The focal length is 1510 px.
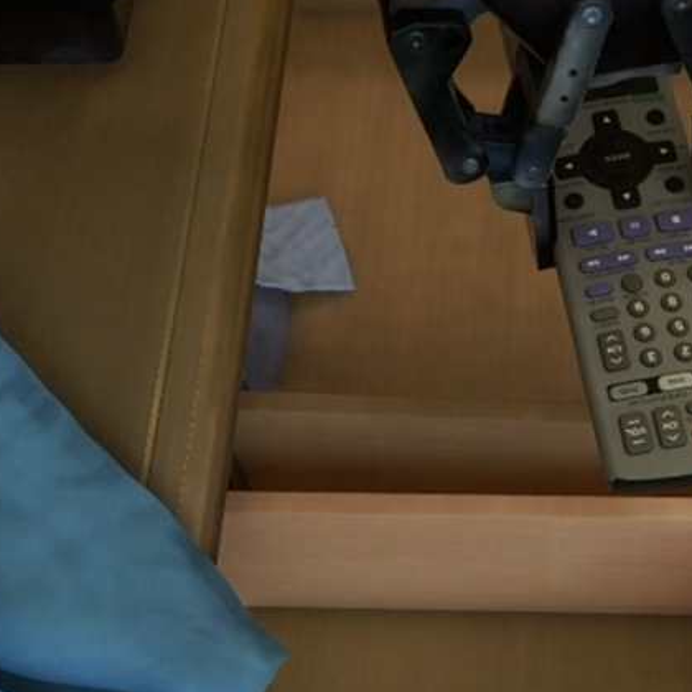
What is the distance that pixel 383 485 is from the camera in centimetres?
60.2

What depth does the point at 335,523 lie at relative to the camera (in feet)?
1.76

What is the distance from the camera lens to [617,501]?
1.704 feet

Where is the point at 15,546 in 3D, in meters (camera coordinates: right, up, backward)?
(-0.096, -0.059, -0.448)

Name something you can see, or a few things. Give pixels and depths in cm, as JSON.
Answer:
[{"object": "remote control", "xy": [628, 343], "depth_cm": 46.1}]

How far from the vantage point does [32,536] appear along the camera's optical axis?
1.481 ft

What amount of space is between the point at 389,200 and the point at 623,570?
280mm

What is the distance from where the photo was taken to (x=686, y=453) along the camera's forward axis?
1.442ft

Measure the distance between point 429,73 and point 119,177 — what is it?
0.546 ft

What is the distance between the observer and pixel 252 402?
1.847 feet

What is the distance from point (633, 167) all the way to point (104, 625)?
0.22m

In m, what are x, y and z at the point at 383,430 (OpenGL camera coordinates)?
(0.014, -0.032, -0.562)

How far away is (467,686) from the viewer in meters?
0.57

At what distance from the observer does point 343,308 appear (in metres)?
0.73
